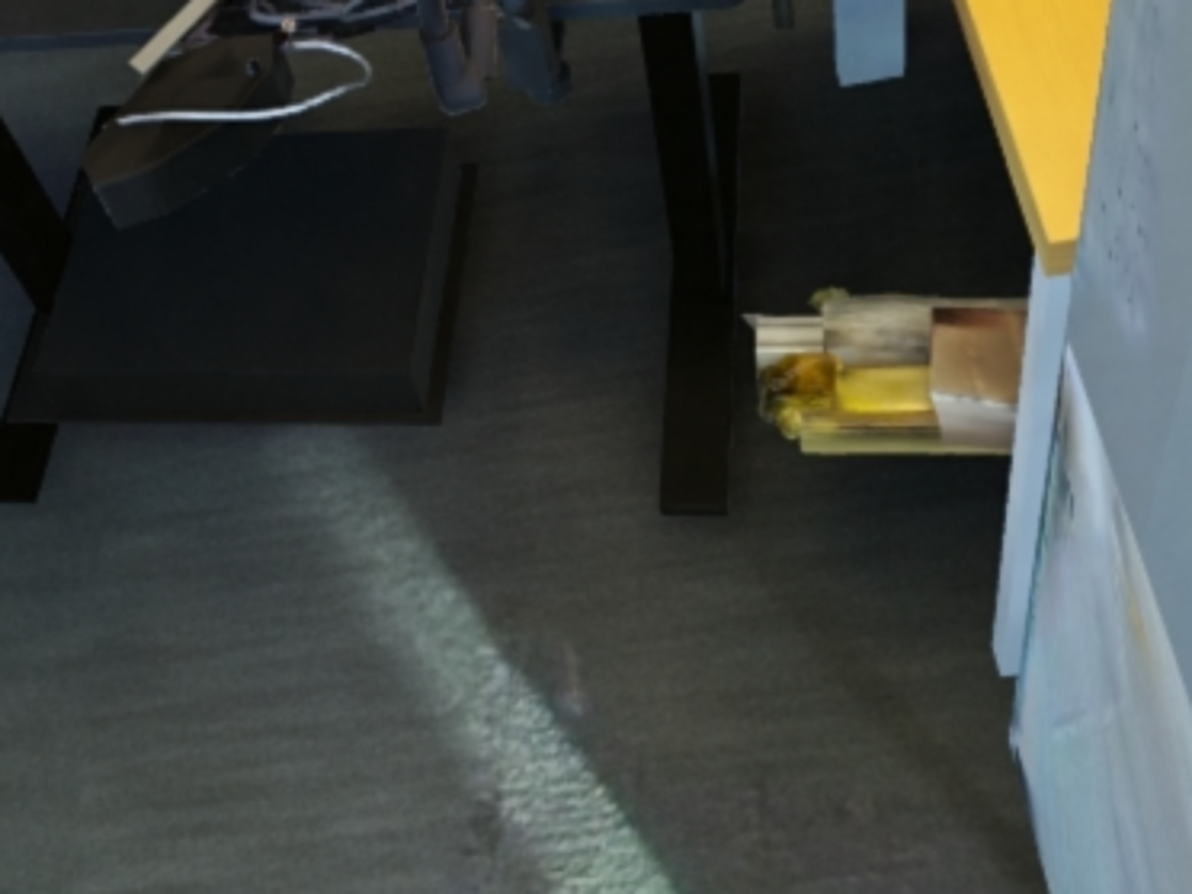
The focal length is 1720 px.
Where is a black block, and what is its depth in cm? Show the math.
Pixel: (139, 165)
Opposite edges: (93, 182), (287, 61)
Size in pixels = √((287 - 93)² + (182 - 61)²) = 229 px
Real size ≈ 17.5 cm
Depth = focal length · real size / size in pixels = 1720 · 17.5 / 229 = 131.4 cm
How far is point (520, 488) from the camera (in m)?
1.90
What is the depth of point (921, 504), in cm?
178.0
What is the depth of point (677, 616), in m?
1.77
